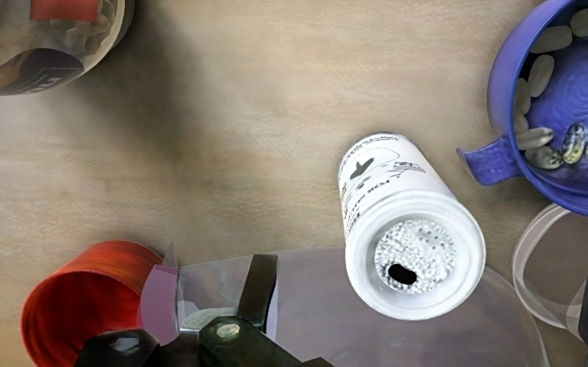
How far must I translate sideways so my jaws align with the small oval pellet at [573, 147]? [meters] Right by 0.099 meters
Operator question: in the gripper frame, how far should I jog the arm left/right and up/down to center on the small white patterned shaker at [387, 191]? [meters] Left by 0.006 meters, up by 0.013 meters
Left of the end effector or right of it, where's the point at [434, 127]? Right
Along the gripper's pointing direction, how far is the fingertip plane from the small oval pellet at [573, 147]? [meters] 0.127 meters
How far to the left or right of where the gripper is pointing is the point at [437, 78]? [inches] Right by 1.2 inches
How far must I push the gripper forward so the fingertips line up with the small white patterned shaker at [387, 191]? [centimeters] 3.8 centimeters
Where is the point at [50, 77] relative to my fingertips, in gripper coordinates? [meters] Left by 0.133 meters, up by 0.051 meters, forward by 0.057 meters
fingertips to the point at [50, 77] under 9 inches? Yes
